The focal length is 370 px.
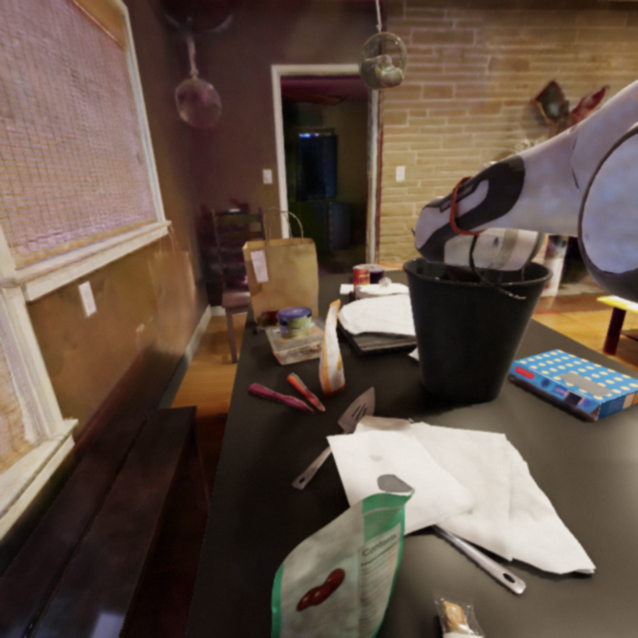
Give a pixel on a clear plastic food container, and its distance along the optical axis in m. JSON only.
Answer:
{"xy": [285, 356], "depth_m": 0.939}

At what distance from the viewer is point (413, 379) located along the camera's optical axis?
0.867 metres

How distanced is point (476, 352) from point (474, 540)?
0.333 metres

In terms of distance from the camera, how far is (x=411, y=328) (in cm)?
103.3

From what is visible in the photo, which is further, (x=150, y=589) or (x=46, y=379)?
(x=150, y=589)

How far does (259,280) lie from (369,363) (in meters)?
0.423

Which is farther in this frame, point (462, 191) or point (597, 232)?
point (462, 191)

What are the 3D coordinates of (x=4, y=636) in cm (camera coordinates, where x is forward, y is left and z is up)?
(66.1, 56.7, -57.3)

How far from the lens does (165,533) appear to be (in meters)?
1.359

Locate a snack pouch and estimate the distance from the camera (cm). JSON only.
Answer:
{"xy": [348, 577], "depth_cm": 31.0}

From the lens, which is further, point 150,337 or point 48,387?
point 150,337

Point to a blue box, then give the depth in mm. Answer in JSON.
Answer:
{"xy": [608, 392], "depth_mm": 714}

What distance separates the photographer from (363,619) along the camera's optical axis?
344mm

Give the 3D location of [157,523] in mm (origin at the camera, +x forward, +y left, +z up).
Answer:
(872, 386, -488)

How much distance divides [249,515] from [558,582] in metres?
0.391

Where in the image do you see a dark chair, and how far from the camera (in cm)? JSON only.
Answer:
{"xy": [233, 301], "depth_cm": 253.8}

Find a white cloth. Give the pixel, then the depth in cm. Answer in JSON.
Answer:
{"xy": [499, 509], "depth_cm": 48.9}

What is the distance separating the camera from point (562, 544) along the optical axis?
45.1 centimetres

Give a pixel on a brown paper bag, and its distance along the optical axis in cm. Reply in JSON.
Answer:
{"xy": [276, 275], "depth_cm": 114.6}

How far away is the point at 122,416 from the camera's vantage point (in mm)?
1294

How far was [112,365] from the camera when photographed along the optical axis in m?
1.487

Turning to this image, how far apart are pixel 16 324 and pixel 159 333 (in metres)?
1.142

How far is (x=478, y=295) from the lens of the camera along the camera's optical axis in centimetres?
63.5
